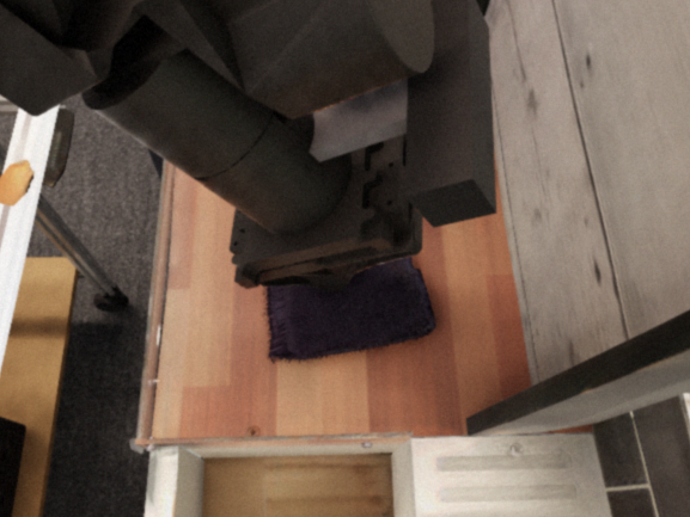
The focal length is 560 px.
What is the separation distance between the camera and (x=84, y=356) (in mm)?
879

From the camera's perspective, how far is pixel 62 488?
0.791 metres

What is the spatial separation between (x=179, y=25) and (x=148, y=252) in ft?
2.793

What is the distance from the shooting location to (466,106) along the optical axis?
0.670 feet

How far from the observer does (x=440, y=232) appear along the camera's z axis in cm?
41.3

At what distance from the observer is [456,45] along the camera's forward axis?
0.719ft

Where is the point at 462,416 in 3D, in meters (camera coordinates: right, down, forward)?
(0.075, 0.102, 0.355)

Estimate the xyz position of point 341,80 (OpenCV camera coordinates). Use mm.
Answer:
(-1, -54, 177)

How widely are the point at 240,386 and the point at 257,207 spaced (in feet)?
0.500

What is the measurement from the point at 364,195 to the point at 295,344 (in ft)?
0.443

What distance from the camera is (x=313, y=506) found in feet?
1.362

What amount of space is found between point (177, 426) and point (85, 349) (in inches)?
24.69

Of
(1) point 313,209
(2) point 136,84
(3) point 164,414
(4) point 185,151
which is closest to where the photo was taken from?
(2) point 136,84

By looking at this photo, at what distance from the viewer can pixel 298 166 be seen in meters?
0.239

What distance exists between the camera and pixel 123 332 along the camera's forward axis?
0.900m

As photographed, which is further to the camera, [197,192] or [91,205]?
[91,205]

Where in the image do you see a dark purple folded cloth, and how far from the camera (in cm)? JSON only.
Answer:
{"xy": [400, 314], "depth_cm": 37.0}

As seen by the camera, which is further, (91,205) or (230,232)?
(91,205)
